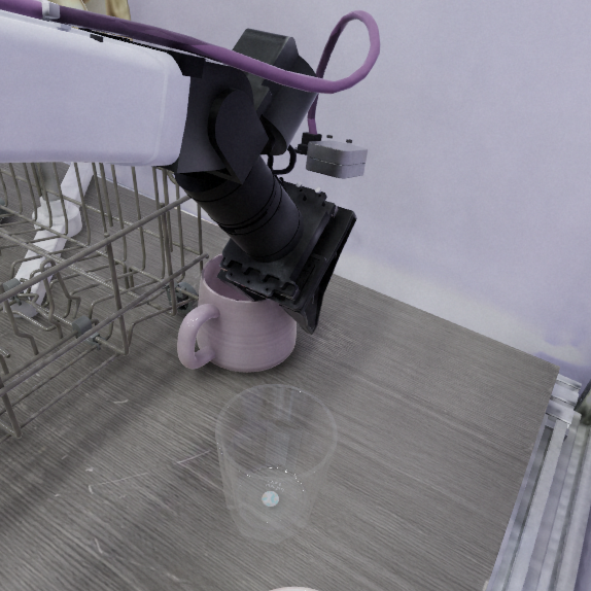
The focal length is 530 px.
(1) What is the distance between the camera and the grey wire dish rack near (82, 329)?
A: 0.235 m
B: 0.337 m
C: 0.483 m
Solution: C
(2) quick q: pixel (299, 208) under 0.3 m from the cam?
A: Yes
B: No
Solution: B
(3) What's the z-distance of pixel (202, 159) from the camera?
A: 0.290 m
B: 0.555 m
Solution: A
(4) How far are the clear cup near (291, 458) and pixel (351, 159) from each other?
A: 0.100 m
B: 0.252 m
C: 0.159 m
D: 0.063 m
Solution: B
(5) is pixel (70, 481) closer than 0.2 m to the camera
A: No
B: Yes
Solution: A
